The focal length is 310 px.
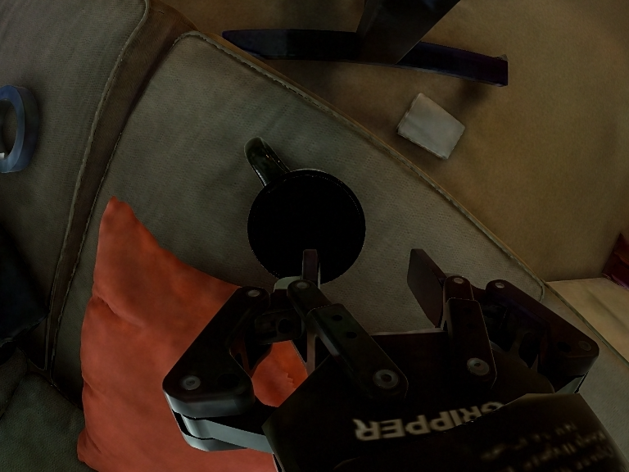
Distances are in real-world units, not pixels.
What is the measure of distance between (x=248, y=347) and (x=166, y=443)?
186mm

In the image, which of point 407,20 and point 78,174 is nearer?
point 78,174

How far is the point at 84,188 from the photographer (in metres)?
0.295

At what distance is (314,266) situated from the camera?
0.142 meters

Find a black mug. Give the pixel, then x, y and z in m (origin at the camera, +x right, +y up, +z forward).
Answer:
(285, 211), at (-0.028, 0.024, 0.303)

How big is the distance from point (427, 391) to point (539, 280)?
1.244 feet

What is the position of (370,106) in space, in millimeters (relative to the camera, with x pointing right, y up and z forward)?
(126, 290, 661)

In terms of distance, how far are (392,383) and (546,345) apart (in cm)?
6.1

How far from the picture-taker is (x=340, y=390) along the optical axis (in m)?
0.073

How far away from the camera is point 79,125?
0.843ft

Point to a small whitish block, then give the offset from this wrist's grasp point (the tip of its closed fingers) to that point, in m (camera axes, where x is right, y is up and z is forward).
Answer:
(443, 138), offset (0.267, 0.237, 0.483)

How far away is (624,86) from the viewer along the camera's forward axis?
592 mm

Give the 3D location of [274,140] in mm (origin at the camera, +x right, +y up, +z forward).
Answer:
(-38, 92, 291)

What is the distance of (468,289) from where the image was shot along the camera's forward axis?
115 millimetres

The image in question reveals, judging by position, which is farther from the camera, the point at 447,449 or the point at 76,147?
the point at 76,147

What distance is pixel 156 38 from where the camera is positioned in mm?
258

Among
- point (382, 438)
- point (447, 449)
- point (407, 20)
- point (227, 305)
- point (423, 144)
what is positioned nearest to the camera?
point (447, 449)

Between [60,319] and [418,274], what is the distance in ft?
1.671

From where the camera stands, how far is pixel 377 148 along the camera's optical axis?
29.9 centimetres
